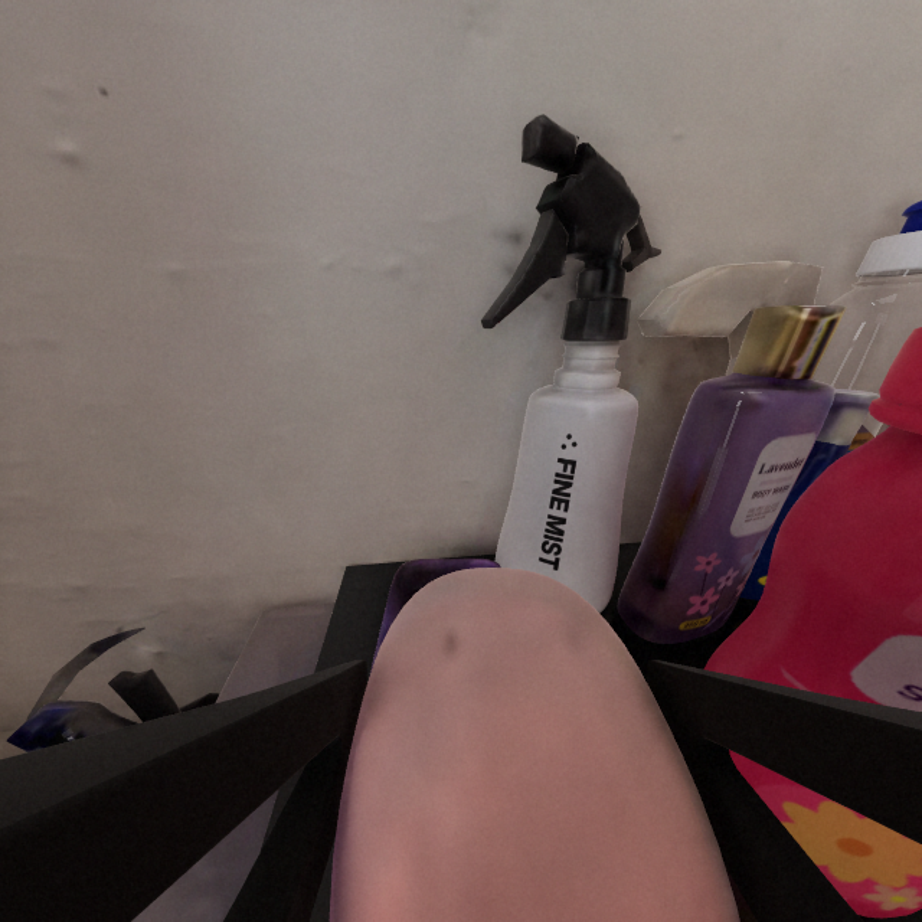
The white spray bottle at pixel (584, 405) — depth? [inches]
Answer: 6
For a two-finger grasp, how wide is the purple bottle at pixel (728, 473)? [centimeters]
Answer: 6
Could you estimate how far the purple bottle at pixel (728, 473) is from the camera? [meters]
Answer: 0.14
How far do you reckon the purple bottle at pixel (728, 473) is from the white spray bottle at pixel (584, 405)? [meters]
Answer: 0.07
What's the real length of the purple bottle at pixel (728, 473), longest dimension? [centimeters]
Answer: 15
